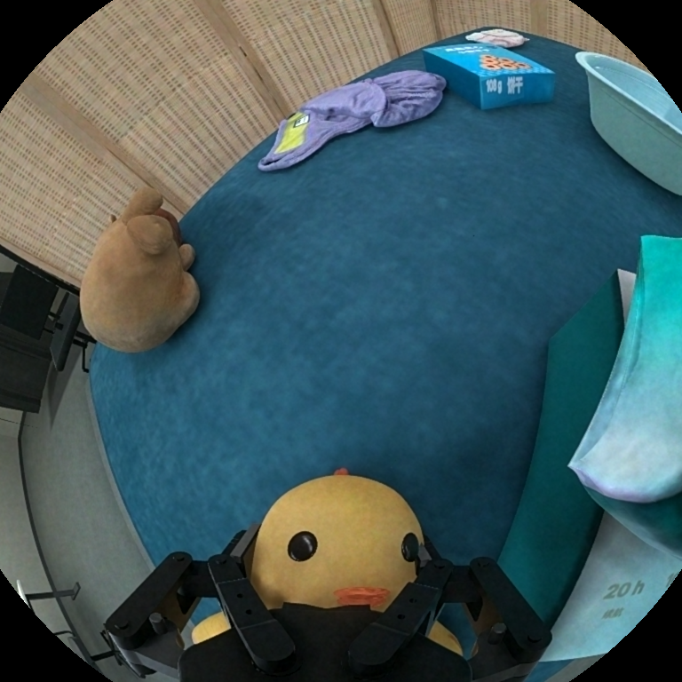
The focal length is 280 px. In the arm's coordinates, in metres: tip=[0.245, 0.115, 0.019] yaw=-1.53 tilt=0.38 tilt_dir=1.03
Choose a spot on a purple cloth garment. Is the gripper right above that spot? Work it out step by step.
Purple cloth garment: at (386, 107)
Going straight down, the gripper lands at: (350, 522)
Error right in the picture ≈ 0.059 m
Error up in the picture ≈ 0.415 m
Picture right, in the arm's axes = (cos(yaw), sin(yaw)) = (cos(-1.53), sin(-1.53)) = (0.041, -0.999)
Picture up, in the arm's axes = (-sin(yaw), cos(yaw)) = (0.999, 0.041)
Move = error right · picture right + error up · picture up = 0.059 · (0.041, -0.999) + 0.415 · (0.999, 0.041) = (0.417, -0.042) m
New position = tip + move = (0.245, 0.115) + (0.417, -0.042) = (0.662, 0.073) m
Length of the move = √(0.417² + (-0.042)²) = 0.419 m
Lined up (within 0.02 m)? 0.419 ≥ 0.02, so no
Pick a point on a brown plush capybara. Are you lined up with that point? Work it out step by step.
Brown plush capybara: at (128, 269)
Going straight down, the gripper lands at: (350, 522)
Error right in the picture ≈ -0.177 m
Error up in the picture ≈ 0.186 m
Picture right, in the arm's axes = (cos(yaw), sin(yaw)) = (cos(-1.53), sin(-1.53)) = (0.041, -0.999)
Picture up, in the arm's axes = (-sin(yaw), cos(yaw)) = (0.999, 0.041)
Move = error right · picture right + error up · picture up = -0.177 · (0.041, -0.999) + 0.186 · (0.999, 0.041) = (0.179, 0.184) m
New position = tip + move = (0.245, 0.115) + (0.179, 0.184) = (0.424, 0.299) m
Length of the move = √(0.179² + 0.184²) = 0.257 m
Lined up (within 0.02 m)? 0.257 ≥ 0.02, so no
